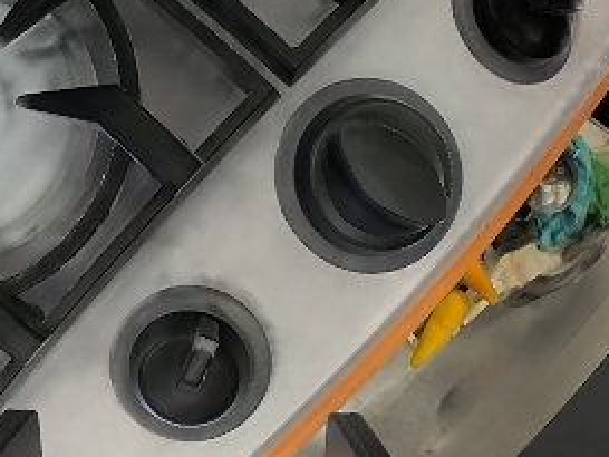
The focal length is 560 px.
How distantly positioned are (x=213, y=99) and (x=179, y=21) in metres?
0.026

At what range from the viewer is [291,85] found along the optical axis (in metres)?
0.162

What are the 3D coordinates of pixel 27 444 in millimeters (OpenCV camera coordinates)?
(-53, 42, 93)

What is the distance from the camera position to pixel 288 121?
0.530 feet

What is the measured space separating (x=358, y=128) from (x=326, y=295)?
53mm

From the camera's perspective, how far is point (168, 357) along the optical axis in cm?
14.6

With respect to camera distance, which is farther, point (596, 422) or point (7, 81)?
point (596, 422)

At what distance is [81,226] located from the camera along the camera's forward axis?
13.9 centimetres

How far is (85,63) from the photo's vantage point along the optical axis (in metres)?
0.150

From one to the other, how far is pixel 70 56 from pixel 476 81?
0.413 feet

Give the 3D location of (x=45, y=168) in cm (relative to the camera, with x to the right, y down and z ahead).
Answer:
(-7.2, -1.9, 14.5)

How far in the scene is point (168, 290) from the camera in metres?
0.157

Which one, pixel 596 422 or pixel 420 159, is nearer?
pixel 420 159

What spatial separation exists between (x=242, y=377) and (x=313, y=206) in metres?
0.053

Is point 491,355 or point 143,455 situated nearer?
point 143,455

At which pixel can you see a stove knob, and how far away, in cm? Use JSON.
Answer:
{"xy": [177, 386], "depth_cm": 14.5}

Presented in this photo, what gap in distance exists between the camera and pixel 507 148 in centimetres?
17.8

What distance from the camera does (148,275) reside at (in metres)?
0.158
